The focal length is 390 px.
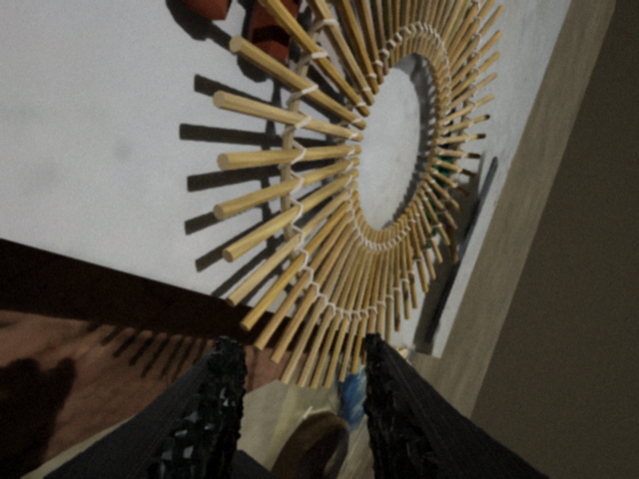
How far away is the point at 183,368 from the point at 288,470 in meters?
0.32

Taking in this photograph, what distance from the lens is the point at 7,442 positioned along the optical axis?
0.27m

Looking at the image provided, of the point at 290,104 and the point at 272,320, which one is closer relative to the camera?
the point at 290,104

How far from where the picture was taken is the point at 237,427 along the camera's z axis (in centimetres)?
9.0

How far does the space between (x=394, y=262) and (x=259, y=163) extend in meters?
0.18

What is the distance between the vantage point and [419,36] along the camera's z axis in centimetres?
22.8

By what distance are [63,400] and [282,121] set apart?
0.29 m

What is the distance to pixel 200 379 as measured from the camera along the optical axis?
0.07 m

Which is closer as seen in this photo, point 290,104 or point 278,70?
point 278,70

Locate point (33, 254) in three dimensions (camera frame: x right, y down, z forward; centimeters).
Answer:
(-18.3, 1.0, 25.1)

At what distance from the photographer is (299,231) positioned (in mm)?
184

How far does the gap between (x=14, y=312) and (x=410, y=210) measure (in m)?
0.28

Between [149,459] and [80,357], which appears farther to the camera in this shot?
[80,357]

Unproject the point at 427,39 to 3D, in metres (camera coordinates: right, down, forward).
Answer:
(0.065, -0.121, 0.238)

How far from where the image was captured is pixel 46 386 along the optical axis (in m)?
0.28

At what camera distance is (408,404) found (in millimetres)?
62

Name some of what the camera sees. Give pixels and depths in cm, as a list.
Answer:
- dark grey metal strip (437, 310): 48.9 cm

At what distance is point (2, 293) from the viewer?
0.24 metres
